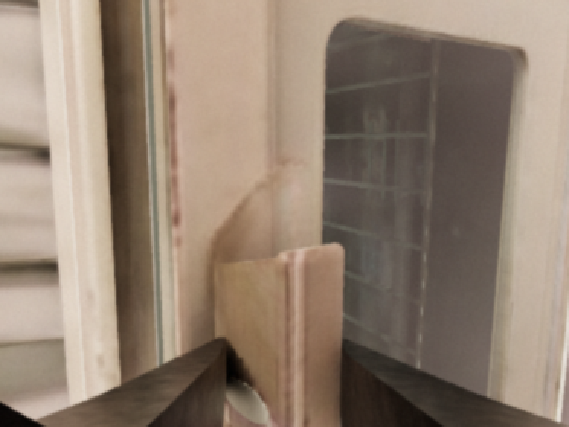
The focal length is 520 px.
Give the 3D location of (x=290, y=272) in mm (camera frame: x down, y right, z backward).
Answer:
(10, 1, -84)

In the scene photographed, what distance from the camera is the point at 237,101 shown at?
101mm

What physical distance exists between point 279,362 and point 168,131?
0.045 metres

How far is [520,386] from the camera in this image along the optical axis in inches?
7.47

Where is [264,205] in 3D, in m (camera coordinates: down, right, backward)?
(-0.002, -0.004, -0.108)

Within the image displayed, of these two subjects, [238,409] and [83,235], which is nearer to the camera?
[238,409]

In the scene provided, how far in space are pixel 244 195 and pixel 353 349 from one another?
37mm

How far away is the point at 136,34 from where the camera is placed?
0.432 feet

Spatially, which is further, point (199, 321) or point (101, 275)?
point (101, 275)

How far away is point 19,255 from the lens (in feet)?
1.271

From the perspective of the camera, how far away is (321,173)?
118 millimetres

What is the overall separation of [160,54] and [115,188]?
0.052 metres

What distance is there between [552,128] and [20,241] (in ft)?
1.168

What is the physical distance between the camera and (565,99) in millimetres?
182

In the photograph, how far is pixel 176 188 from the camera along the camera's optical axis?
0.095 meters

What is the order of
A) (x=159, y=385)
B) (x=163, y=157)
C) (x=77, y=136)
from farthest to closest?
(x=77, y=136), (x=163, y=157), (x=159, y=385)

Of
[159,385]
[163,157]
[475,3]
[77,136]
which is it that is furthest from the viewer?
[475,3]

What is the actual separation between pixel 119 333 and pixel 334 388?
7.1cm

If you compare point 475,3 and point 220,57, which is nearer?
point 220,57

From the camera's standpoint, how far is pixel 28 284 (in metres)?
0.389

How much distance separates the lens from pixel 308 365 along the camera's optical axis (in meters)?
0.089

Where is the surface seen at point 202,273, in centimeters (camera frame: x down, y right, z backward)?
(1.2, -1.6, -10.1)

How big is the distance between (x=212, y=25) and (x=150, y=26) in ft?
0.041
